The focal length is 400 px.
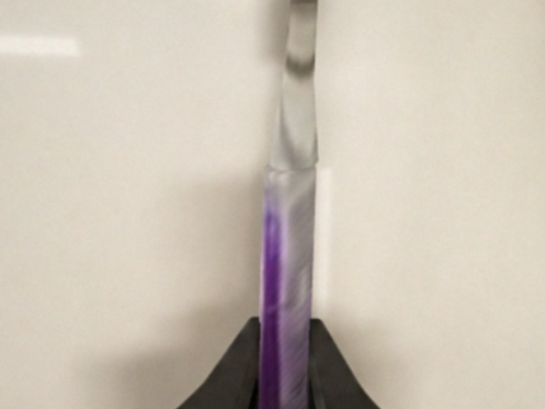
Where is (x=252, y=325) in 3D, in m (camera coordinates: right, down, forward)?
(-0.004, 0.031, 0.096)

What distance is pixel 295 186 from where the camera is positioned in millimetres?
94

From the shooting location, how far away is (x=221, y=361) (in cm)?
7.9

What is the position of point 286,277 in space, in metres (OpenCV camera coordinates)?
(0.004, 0.018, 0.095)

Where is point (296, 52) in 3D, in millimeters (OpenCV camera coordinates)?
(7, -34, 94)

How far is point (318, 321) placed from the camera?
9.9 cm

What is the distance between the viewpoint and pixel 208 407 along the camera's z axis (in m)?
0.064

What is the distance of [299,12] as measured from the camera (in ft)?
0.306

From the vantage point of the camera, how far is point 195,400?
66mm

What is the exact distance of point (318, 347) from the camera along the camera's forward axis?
0.085 m

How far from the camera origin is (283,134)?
9.4 centimetres

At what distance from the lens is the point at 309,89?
95 millimetres
